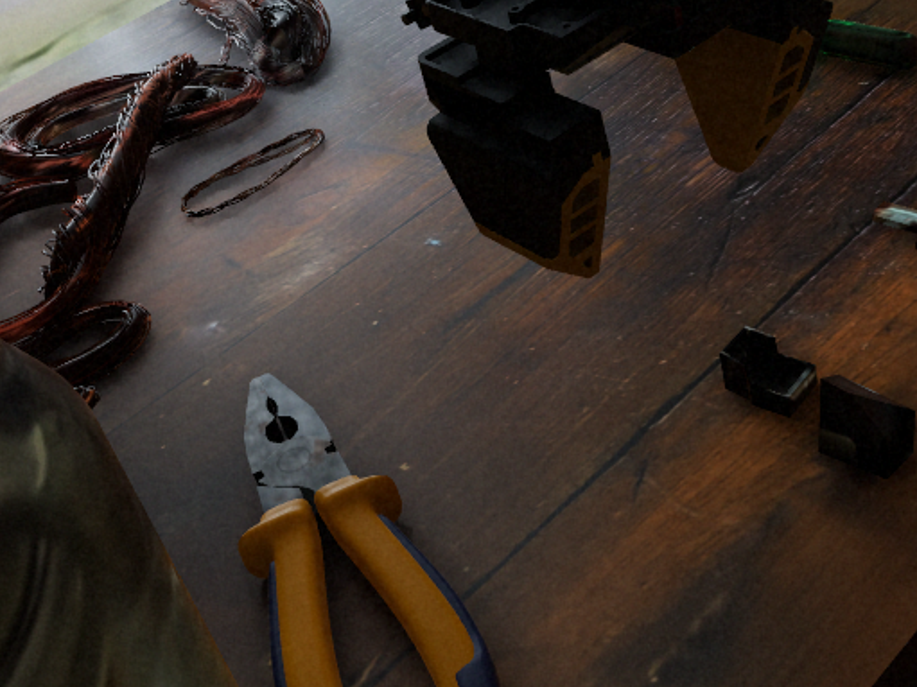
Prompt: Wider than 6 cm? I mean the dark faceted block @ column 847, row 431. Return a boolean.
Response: false

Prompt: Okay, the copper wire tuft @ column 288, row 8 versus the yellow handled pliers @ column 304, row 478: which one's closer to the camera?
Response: the yellow handled pliers

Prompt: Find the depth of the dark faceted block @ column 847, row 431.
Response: 45.7 cm

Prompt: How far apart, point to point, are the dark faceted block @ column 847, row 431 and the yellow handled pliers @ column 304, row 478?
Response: 18.8 cm

